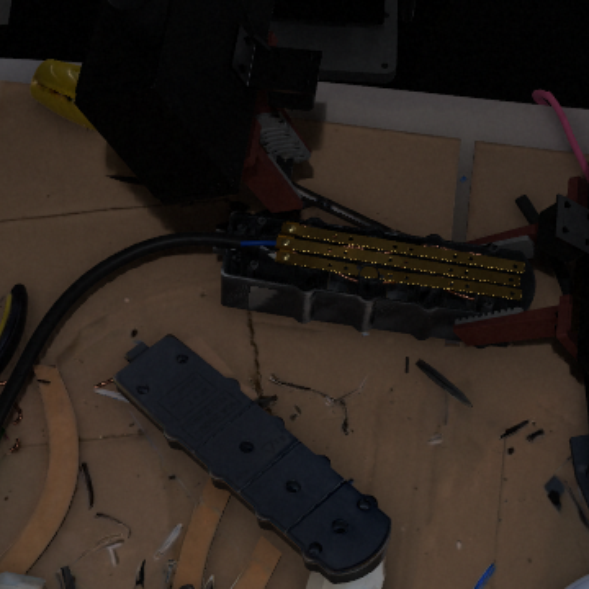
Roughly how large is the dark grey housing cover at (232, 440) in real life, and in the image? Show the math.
Real size ≈ 18.3 cm
Endpoints: (127, 352), (379, 565)
Size in pixels = √((379 − 127)² + (565 − 352)²) = 330 px
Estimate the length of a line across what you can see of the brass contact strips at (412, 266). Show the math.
Real size ≈ 14.9 cm
Endpoints: (255, 240), (520, 285)
Size in pixels = √((520 − 255)² + (285 − 240)²) = 269 px
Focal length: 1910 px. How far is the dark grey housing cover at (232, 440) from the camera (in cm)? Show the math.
Distance = focal length × real size / size in pixels = 1910 × 18.3 / 330 = 105.9 cm
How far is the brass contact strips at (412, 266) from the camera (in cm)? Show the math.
Distance = focal length × real size / size in pixels = 1910 × 14.9 / 269 = 105.8 cm
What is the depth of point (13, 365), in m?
1.056
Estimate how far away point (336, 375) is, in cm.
106.8
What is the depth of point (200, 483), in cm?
102.8
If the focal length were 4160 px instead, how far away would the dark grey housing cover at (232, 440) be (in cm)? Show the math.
Distance = focal length × real size / size in pixels = 4160 × 18.3 / 330 = 230.7 cm
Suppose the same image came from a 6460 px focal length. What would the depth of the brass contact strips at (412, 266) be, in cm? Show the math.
Distance = focal length × real size / size in pixels = 6460 × 14.9 / 269 = 357.8 cm
